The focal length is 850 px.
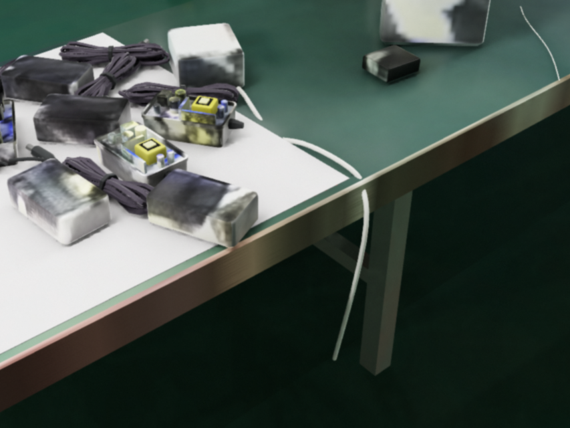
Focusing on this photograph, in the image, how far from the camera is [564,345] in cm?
160.7

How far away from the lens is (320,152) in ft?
2.18

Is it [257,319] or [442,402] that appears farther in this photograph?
[257,319]

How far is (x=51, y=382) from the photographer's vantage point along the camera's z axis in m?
0.52

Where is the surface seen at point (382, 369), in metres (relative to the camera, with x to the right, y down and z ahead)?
(0.177, 0.282, 1.547)

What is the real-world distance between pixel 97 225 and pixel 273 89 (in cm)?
23.8

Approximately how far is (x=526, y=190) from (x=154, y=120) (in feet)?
4.91

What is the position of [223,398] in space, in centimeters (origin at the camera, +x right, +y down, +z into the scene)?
(-10.8, 32.3, 149.2)

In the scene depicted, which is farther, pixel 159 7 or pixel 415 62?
pixel 159 7

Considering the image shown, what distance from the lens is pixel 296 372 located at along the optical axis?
1.54 m

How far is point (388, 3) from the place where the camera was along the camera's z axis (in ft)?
2.62

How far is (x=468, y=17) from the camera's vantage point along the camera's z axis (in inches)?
31.75

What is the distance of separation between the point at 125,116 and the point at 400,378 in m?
0.99

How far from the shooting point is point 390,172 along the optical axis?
0.66 meters

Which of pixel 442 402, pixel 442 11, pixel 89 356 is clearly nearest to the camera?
pixel 89 356

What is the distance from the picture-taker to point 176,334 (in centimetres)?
161.7

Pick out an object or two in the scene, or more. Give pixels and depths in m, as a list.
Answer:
- adapter case [219, 217]: 0.564 m

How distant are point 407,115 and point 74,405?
97.9 cm
